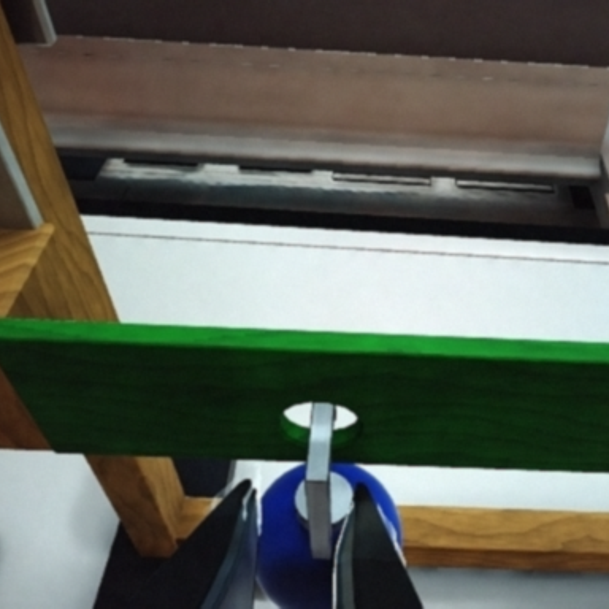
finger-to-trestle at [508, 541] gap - 12.2 centimetres
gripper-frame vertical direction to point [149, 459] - down
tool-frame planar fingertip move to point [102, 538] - 8.5 centimetres to the left, then 9.8 centimetres down
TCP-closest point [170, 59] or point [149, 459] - point [149, 459]
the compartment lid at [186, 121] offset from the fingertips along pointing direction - 33.5 centimetres
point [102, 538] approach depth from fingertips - 8.4 centimetres
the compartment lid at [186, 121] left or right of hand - left
